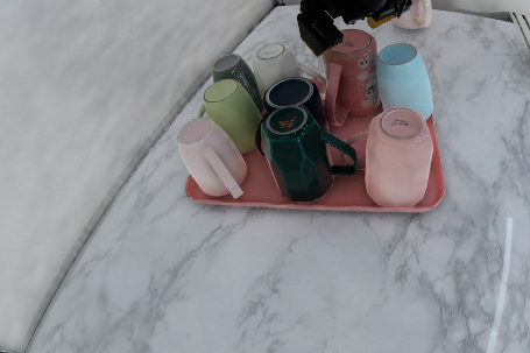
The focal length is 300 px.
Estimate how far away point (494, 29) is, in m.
0.506
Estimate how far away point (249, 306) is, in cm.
33.9
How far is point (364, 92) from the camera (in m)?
0.420
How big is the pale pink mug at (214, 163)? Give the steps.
Real span ≈ 12.7 cm
Endpoints: (188, 121), (236, 197)
Span in pixels = √((236 − 188)² + (197 − 121)²) = 90 px
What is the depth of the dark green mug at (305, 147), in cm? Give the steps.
Real span ≈ 8.3 cm
Endpoints: (271, 171), (328, 132)
Span in pixels = √((328 − 271)² + (171 − 132)²) = 69 px
Distance from the camera = focal length × real span / span in pixels = 300 × 8.3 / 69 = 36.1 cm
